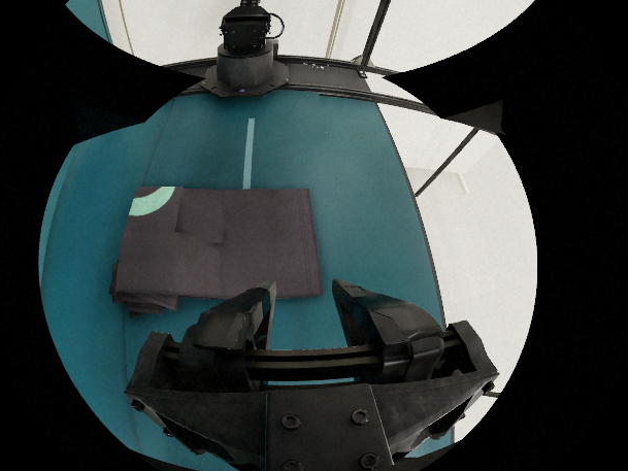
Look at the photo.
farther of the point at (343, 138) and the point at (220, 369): the point at (343, 138)
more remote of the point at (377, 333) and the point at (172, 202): the point at (172, 202)
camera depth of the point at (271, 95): 443 mm
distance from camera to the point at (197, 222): 298 mm
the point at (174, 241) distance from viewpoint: 268 mm
